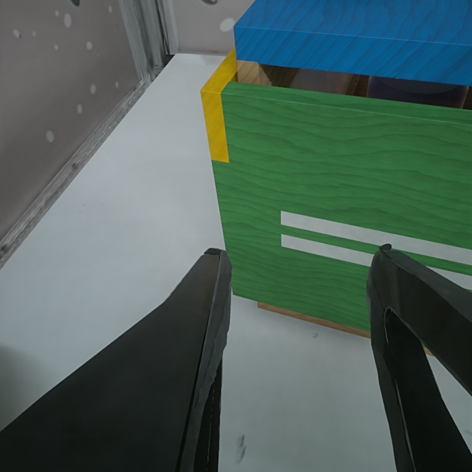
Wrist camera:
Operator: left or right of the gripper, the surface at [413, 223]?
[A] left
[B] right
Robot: B
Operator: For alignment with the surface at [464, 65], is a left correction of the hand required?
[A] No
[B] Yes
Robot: A
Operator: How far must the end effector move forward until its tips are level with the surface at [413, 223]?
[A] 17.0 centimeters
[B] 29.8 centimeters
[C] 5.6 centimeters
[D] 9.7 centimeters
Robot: C
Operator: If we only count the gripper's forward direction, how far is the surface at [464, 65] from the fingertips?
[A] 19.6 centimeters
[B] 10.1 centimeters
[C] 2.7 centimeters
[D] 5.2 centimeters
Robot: D
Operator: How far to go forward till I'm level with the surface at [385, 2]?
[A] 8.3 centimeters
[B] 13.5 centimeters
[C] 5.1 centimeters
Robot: A
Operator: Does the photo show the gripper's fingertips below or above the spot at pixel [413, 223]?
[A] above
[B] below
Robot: B
